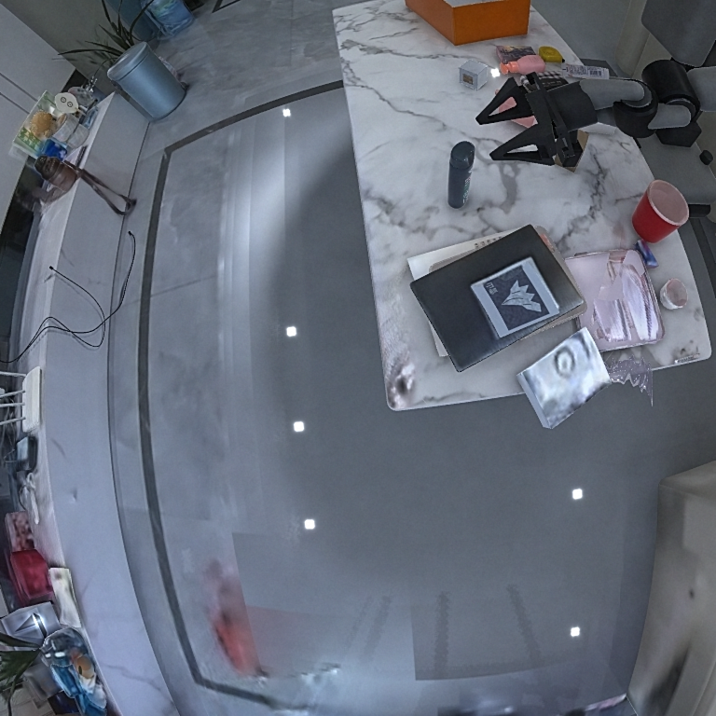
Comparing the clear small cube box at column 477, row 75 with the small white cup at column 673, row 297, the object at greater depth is the clear small cube box.
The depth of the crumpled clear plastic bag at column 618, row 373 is 42 centimetres.
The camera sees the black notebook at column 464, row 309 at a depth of 43 centimetres.
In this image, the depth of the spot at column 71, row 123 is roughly 93 centimetres.
